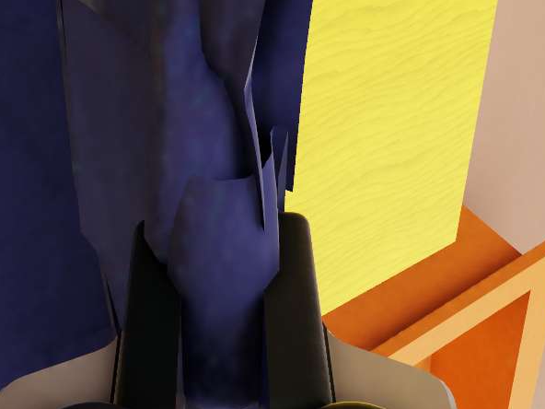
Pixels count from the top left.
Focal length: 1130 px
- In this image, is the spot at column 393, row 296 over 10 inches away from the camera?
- Yes
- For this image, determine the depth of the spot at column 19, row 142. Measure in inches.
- Maybe 12.1 inches.
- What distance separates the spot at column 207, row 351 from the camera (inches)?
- About 5.0 inches.
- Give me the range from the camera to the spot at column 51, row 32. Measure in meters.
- It's roughly 0.291 meters from the lens.
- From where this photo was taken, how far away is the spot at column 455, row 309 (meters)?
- That's 0.571 meters.
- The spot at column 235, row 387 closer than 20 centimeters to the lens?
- Yes
